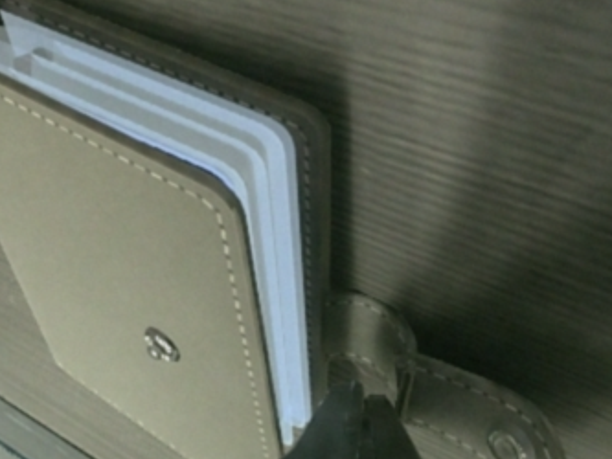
**Question:** Could you estimate how far the point at (70, 136) is from the camera in inches? No need to be exact.
**Answer:** approx. 5 inches

**Question:** What's the camera's distance to the grey card holder at pixel (56, 116) in inches? No need to be exact.
**Answer:** approx. 5 inches

**Question:** Find the distance between the point at (230, 379) and the camera. Use inches. No need to be exact.
**Answer:** approx. 6 inches

**Question:** Please compute the straight-line distance between the point at (269, 107) and the point at (17, 147). Use inches. No need to be exact.
**Answer:** approx. 2 inches

